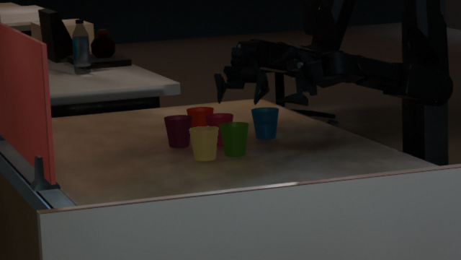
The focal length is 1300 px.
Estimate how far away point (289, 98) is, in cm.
336.8
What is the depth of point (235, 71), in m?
3.591
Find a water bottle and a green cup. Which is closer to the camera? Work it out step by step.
Water bottle: at (82, 68), depth ≈ 506.5 cm
Green cup: at (237, 133), depth ≈ 344.9 cm
Depths: 344.9 < 506.5
Closer: green cup
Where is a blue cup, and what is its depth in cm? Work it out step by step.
Pixel: (270, 117)
Edge pixels: (253, 123), (277, 123)
Apparent size = 277 − 253 = 24 px
Real size ≈ 6.7 cm
Depth = focal length × real size ÷ apparent size = 1300 × 6.7 ÷ 24 = 362.9 cm
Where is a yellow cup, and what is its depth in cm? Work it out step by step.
Pixel: (204, 151)
Edge pixels: (191, 143), (216, 143)
Apparent size = 216 − 191 = 25 px
Real size ≈ 6.6 cm
Depth = focal length × real size ÷ apparent size = 1300 × 6.6 ÷ 25 = 343.2 cm
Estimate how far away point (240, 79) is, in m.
3.617
